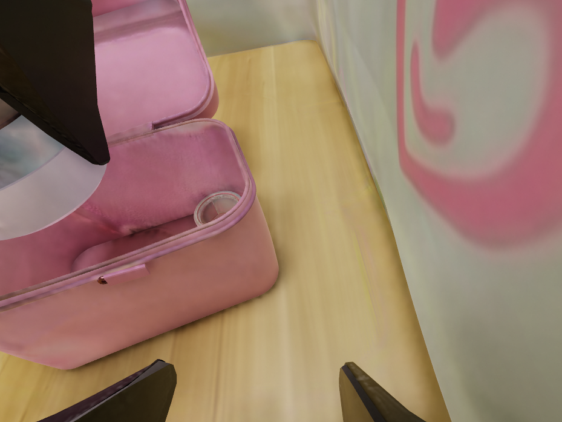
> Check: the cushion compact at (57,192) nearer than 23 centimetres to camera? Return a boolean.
true
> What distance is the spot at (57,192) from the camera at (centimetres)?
The spot at (57,192) sits about 14.0 centimetres away.
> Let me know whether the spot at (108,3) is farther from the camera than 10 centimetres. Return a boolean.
true
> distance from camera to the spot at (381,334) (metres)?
Maybe 0.199 metres.
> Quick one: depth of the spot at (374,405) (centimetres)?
The depth is 6.3 centimetres.
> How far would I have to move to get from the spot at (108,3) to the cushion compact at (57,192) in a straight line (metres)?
~0.201 metres
